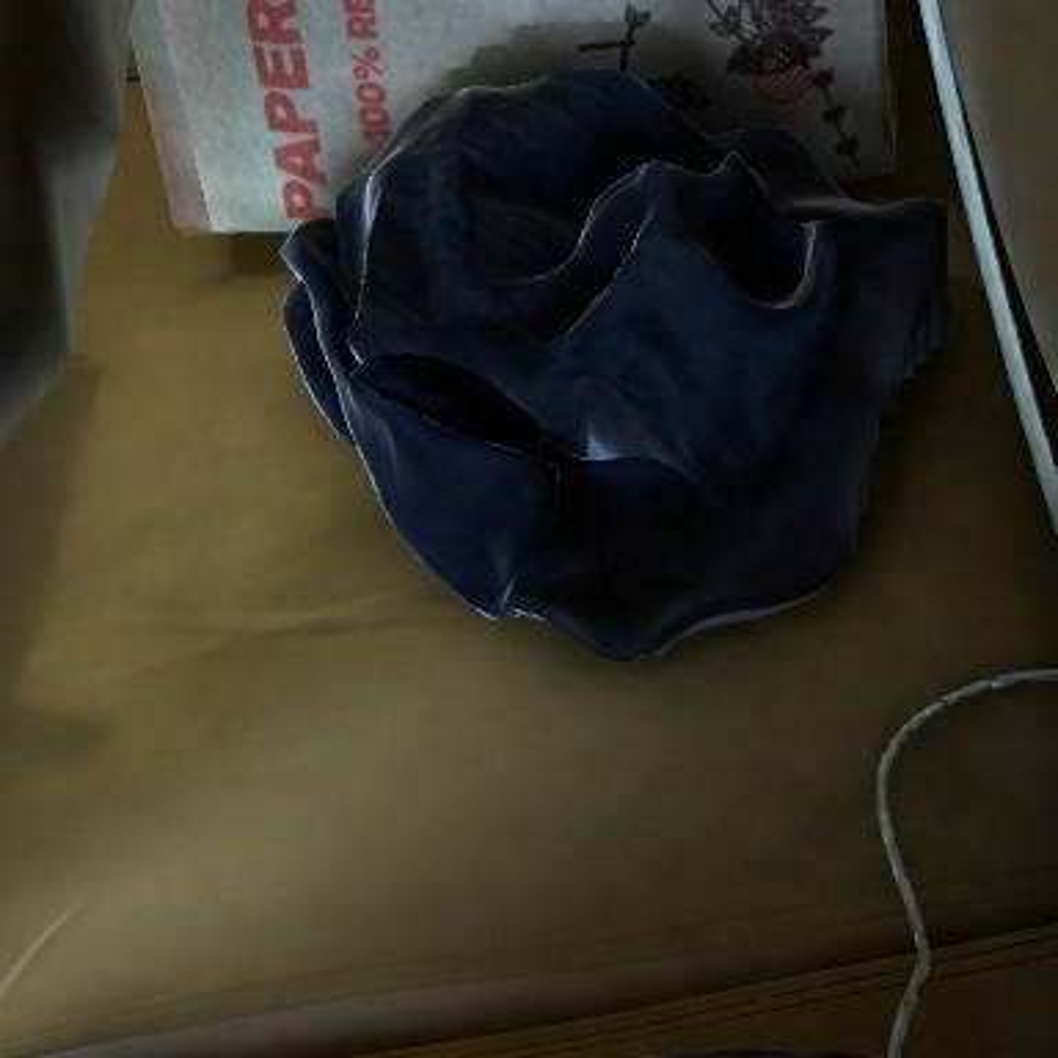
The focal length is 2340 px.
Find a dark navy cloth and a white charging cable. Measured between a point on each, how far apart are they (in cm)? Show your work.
Dark navy cloth: pixel (720, 376), depth ≈ 79.0 cm
White charging cable: pixel (880, 792), depth ≈ 73.4 cm
Difference in the image plane ≈ 14.0 cm
Depth difference = 79.0 − 73.4 = 5.6 cm
Total distance = √(difference in the image plane² + depth difference²) = √(14.0² + 5.6²) = 15.1 cm
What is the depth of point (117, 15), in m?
0.349
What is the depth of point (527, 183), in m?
0.848
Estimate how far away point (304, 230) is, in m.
0.895
